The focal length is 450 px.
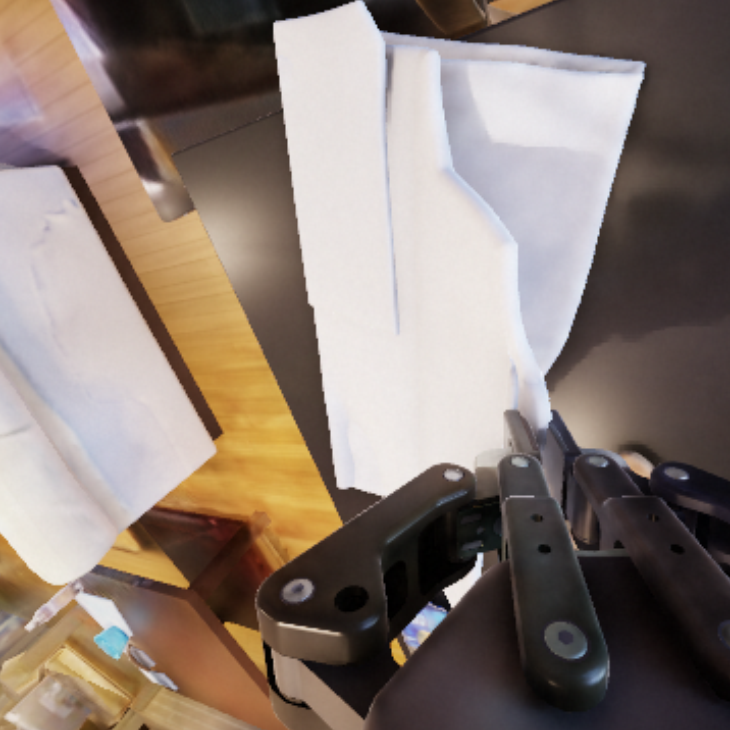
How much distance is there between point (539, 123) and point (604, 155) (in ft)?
0.096

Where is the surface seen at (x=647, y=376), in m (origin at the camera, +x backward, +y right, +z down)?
(-0.205, 0.147, 0.003)

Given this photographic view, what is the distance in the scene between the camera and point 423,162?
17.2 centimetres

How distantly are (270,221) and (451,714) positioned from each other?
25.9cm

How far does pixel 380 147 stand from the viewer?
0.187m

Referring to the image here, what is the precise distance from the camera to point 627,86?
145 mm

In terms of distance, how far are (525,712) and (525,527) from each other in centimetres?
3.1

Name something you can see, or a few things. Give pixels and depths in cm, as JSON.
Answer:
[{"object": "white towel", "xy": [492, 178], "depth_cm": 18.5}]

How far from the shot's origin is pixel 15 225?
1368 millimetres

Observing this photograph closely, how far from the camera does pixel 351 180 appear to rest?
0.205m

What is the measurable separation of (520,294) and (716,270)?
8.3 cm

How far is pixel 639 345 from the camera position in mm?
200

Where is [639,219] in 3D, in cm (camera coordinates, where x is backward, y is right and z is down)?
(-17.3, 12.3, -6.5)

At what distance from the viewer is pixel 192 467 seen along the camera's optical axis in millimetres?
1764

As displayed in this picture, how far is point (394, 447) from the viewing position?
0.920 feet
